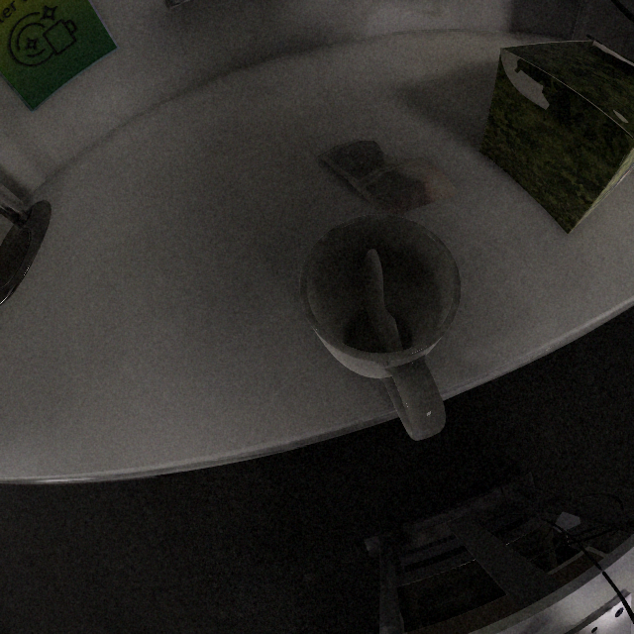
[request] Can you tell how much farther the camera is from the spot at pixel 346,544 than from the spot at pixel 454,52 (mm)? Format: JSON
[reply] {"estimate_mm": 537}
[request] nearer the camera? the long slender strip at 374,281 or the spot at pixel 351,272
Format: JSON
[reply] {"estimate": "long slender strip at 374,281"}
[request] Looking at this photo, what's the depth of the mug at 328,293 (mm)? Format: JSON
[reply] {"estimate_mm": 178}
[request] Where along the depth axis is the spot at pixel 606,476, counting from the camera (mm)? Format: JSON
[reply] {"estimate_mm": 769}
